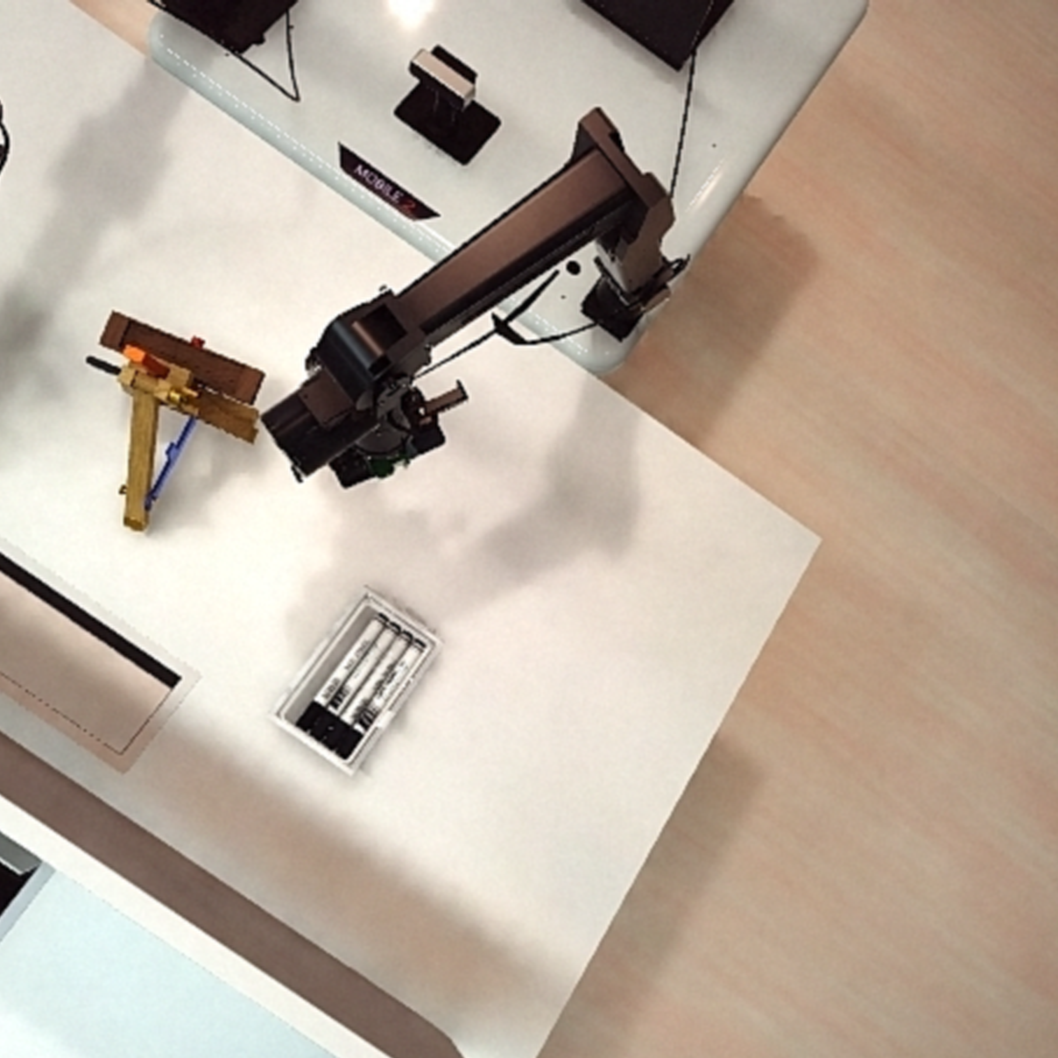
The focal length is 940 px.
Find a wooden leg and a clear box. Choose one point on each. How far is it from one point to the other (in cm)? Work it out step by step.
Wooden leg: at (131, 518), depth ≈ 94.2 cm
Clear box: at (280, 711), depth ≈ 92.4 cm
Gap in the image plane ≈ 24.6 cm
Depth gap = 94.2 - 92.4 = 1.8 cm
Straight-line distance = sqrt(gap in the image plane^2 + depth gap^2) = sqrt(24.6^2 + 1.8^2) = 24.7 cm
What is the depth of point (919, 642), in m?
1.980
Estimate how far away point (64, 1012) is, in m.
0.847
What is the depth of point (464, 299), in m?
0.669
